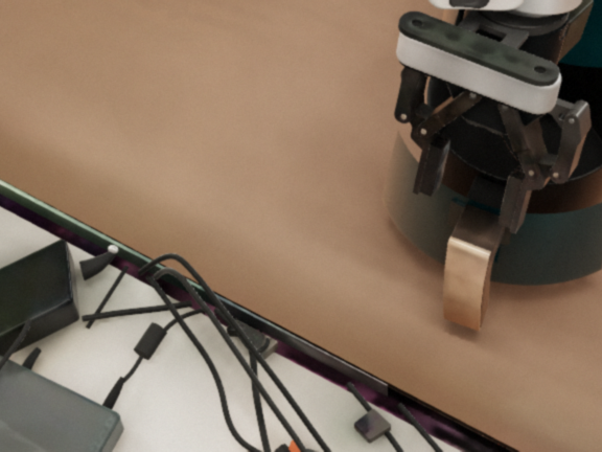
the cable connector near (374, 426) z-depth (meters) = 1.42
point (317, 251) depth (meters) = 1.50
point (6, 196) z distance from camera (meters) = 1.57
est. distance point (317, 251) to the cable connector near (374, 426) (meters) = 0.17
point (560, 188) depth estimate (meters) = 1.37
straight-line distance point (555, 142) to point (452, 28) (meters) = 0.35
